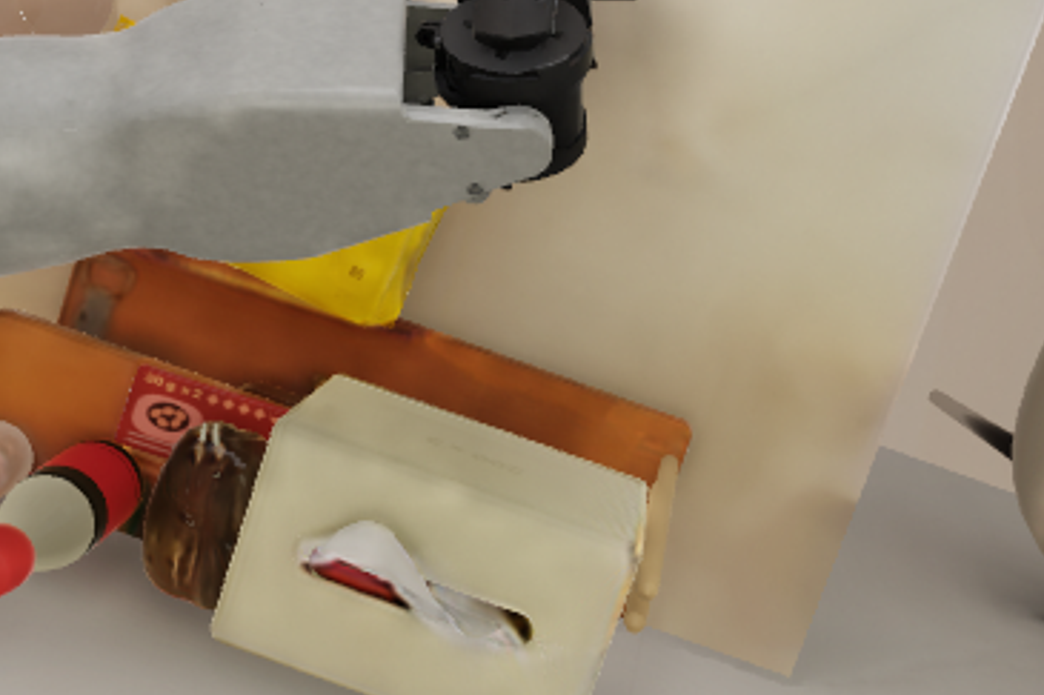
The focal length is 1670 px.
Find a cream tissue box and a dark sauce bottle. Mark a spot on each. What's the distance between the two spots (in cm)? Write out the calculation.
Cream tissue box: pixel (341, 576), depth ≈ 84.1 cm
Dark sauce bottle: pixel (95, 484), depth ≈ 88.8 cm
Offset in the image plane ≈ 14.5 cm
Depth offset = 88.8 - 84.1 = 4.7 cm
Straight-line distance = sqrt(offset in the image plane^2 + depth offset^2) = sqrt(14.5^2 + 4.7^2) = 15.2 cm
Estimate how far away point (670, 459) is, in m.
1.05
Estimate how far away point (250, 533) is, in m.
0.84
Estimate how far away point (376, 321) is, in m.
1.03
